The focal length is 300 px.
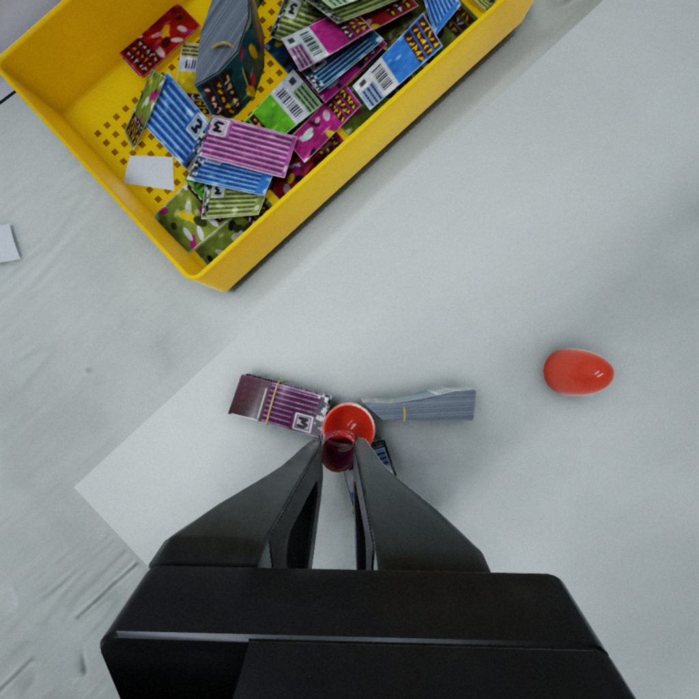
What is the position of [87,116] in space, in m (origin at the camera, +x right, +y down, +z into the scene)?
(-0.152, -0.135, 0.172)

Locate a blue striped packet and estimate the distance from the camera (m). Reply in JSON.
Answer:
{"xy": [175, 123], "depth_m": 0.168}

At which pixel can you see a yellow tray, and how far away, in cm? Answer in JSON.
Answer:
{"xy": [54, 60], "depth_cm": 15.4}

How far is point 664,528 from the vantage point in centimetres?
17.0

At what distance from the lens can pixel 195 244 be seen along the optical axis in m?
0.17

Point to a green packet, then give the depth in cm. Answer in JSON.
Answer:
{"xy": [146, 102], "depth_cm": 16.8}

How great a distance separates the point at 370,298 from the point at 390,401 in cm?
6.2

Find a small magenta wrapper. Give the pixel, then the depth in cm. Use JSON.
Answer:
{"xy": [333, 458], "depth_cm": 13.2}

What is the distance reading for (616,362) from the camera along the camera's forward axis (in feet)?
0.57

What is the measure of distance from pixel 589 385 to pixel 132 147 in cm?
28.0

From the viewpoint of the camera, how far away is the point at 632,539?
170 millimetres

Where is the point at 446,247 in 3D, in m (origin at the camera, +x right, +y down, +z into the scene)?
(0.058, -0.061, 0.177)

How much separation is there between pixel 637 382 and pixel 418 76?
20.3 cm

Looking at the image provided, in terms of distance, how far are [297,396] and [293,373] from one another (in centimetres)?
2.0

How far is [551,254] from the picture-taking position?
6.96 inches

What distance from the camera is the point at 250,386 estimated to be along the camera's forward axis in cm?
16.0

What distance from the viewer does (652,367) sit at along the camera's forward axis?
0.17 metres

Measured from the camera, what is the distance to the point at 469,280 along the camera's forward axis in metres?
0.18
